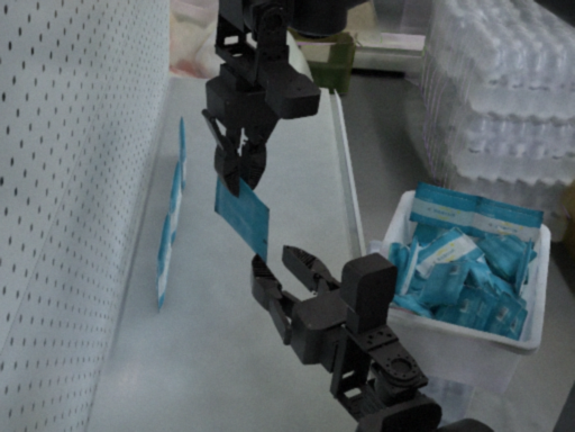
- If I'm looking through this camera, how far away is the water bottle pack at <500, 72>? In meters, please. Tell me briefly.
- Estimated at 2.26 meters.
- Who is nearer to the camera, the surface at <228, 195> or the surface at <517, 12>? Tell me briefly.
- The surface at <228, 195>, by the look of it.
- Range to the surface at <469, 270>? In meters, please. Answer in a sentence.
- I'd say 1.50 meters.
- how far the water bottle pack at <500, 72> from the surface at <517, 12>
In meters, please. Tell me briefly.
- About 0.39 meters apart.
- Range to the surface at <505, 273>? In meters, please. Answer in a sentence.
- The surface at <505, 273> sits about 1.58 meters away.
